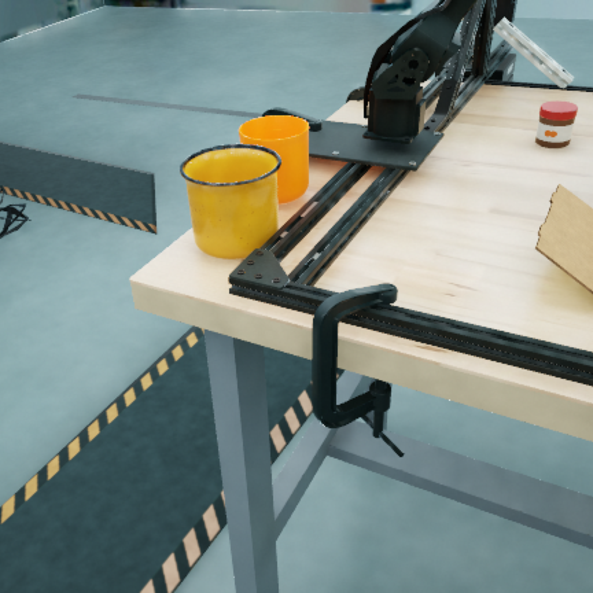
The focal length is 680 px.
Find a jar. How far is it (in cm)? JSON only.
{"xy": [557, 120], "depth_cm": 90.2}
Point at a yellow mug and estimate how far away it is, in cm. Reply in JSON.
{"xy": [218, 190], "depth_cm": 70.3}
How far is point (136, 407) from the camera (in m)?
1.778
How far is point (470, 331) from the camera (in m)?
0.589
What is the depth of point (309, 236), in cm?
78.5
